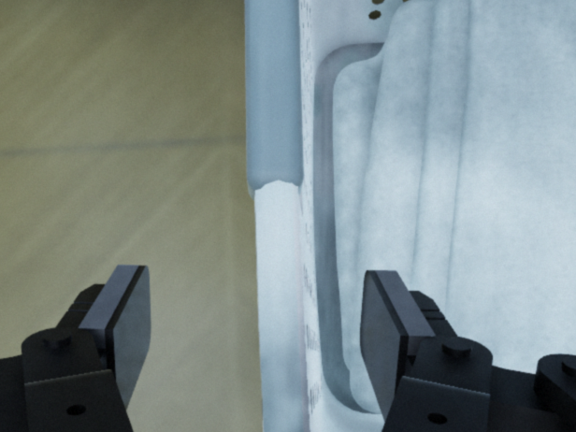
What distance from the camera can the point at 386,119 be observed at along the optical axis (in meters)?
0.30

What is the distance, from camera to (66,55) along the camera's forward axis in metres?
0.36

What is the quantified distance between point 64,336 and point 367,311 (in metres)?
0.07

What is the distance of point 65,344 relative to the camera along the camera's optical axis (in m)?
0.11

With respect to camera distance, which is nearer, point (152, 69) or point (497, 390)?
point (497, 390)

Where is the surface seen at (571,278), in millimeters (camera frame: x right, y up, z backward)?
(114, -25, -267)

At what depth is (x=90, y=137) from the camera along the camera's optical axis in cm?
35.2

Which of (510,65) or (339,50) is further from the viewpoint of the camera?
(339,50)

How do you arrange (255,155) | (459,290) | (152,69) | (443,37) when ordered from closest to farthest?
(255,155) → (459,290) → (443,37) → (152,69)

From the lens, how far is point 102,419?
7.9cm

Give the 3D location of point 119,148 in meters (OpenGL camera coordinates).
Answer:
(-0.093, 0.037, -0.352)

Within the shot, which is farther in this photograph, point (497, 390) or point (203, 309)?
point (203, 309)

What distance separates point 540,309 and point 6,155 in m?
0.28

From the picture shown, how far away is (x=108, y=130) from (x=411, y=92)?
0.17 meters

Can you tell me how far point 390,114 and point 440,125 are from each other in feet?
0.08

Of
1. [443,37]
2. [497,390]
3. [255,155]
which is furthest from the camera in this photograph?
[443,37]

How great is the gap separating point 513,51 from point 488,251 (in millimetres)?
91

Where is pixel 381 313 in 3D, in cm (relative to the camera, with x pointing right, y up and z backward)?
(1.9, -2.1, -13.6)

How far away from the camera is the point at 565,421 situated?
10.1 cm

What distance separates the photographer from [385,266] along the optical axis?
28.9 cm

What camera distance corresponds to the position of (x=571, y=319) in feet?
0.87

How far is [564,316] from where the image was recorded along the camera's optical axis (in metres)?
0.26

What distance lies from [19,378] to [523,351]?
8.39 inches
